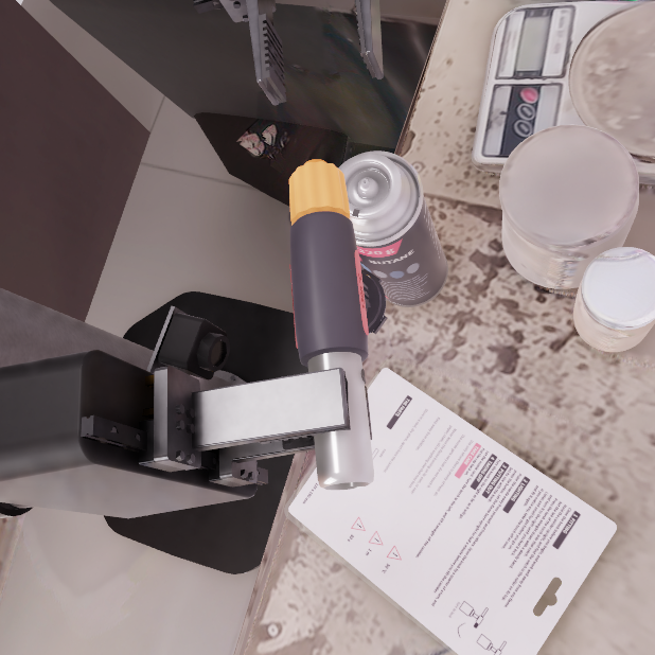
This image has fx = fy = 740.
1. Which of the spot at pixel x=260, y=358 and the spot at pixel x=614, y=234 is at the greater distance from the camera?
The spot at pixel x=260, y=358 is the farther one.
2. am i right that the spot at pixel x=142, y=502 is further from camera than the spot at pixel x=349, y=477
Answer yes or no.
yes
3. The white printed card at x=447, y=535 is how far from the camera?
The depth is 549 millimeters.
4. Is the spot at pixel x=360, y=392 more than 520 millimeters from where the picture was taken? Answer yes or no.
no
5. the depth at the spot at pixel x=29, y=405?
It's 269 millimeters away.
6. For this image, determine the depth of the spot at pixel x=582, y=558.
The camera is 521 millimeters from the spot at pixel x=582, y=558.
